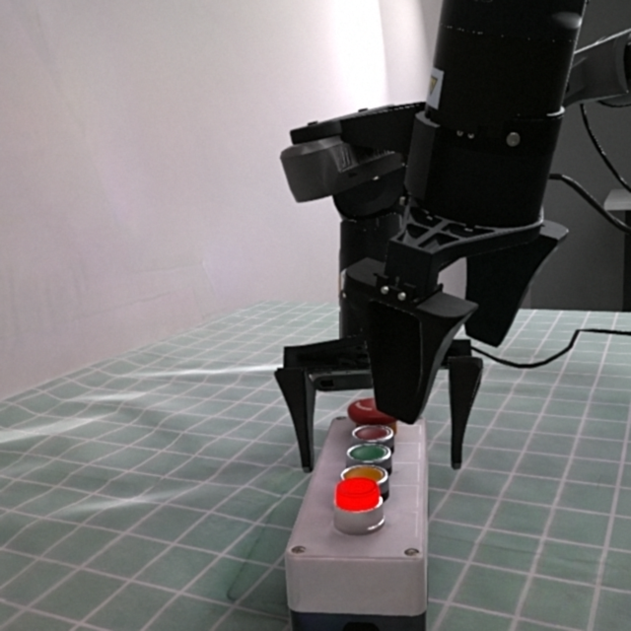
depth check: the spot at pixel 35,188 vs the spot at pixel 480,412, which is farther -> spot at pixel 35,188
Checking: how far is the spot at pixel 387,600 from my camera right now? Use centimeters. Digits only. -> 35.2
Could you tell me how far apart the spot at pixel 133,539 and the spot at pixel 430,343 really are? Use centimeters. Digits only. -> 29.8
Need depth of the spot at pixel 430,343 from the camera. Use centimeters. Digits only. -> 30.8
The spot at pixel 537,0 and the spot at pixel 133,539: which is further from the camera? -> spot at pixel 133,539
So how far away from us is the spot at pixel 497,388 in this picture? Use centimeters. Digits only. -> 76.6
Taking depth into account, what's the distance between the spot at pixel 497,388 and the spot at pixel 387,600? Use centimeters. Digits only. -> 44.4
